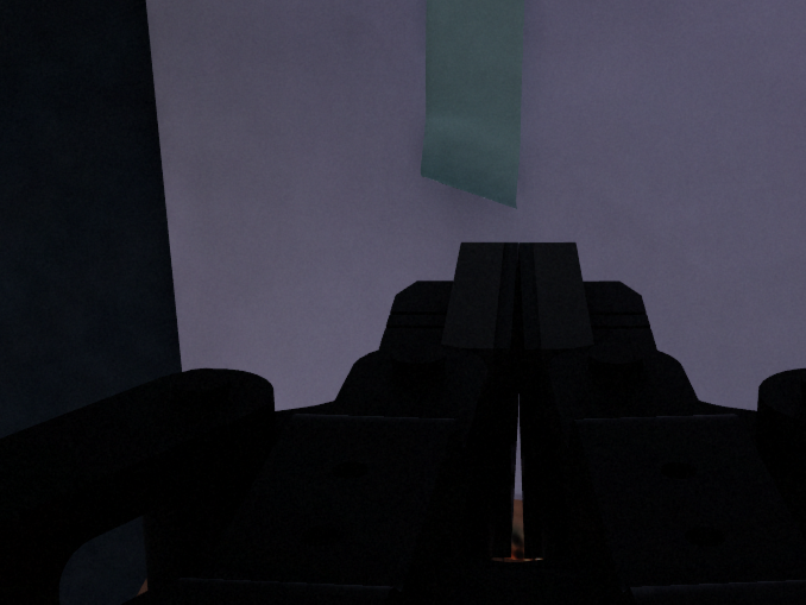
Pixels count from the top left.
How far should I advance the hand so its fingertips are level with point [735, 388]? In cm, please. 10.5
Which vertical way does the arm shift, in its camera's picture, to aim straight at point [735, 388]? down
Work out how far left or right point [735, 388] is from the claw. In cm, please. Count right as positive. 4.2
